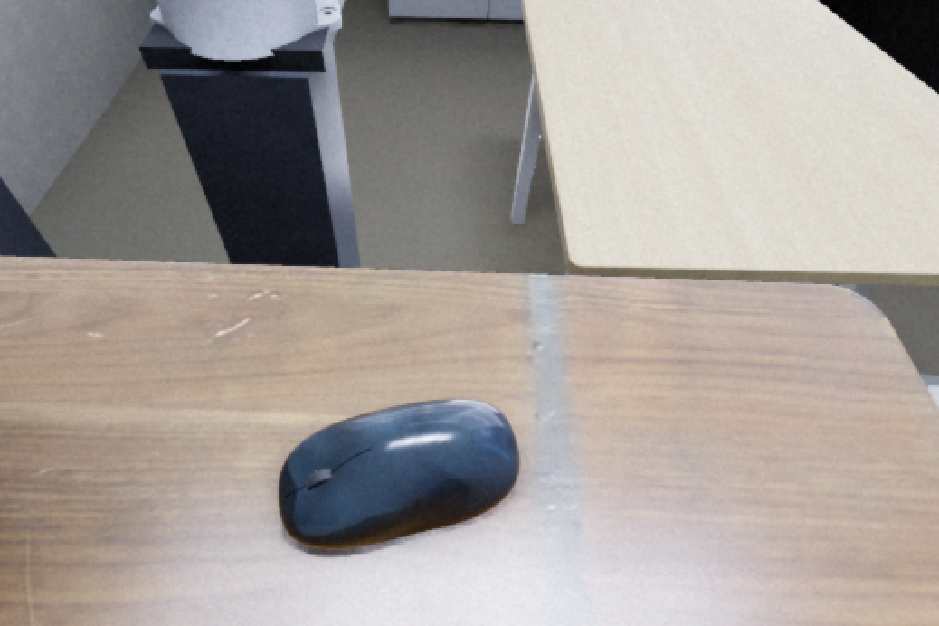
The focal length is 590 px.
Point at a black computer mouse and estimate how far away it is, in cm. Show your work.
Pixel: (388, 471)
Edge pixels: (278, 500), (517, 442)
Apparent size = sqrt((517 - 278)**2 + (500 - 442)**2) = 246 px
True size ~ 11.8 cm
Depth = focal length * true size / apparent size = 590 * 11.8 / 246 = 28.3 cm
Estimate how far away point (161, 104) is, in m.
2.025
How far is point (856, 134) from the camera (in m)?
0.915
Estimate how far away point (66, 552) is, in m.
0.276
